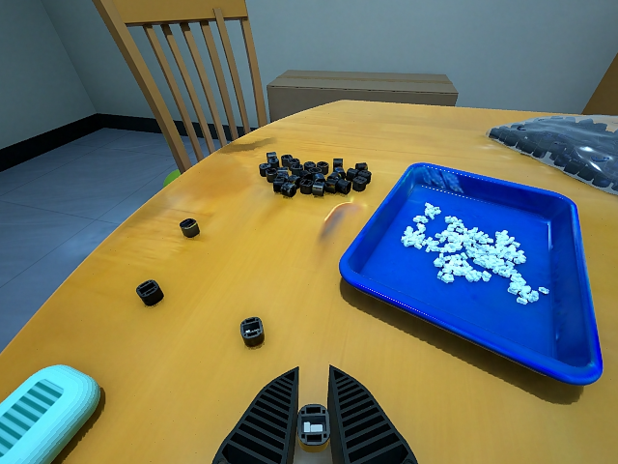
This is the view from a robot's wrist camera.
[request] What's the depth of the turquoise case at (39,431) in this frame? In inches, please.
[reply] 5.5 inches
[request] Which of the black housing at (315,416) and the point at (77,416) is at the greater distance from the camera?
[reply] the point at (77,416)
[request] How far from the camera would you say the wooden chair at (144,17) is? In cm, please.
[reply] 72.4 centimeters
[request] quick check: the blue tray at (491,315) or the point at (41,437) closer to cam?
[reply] the point at (41,437)
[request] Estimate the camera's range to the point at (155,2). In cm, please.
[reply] 73.1 centimeters
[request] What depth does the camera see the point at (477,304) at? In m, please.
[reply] 0.209 meters
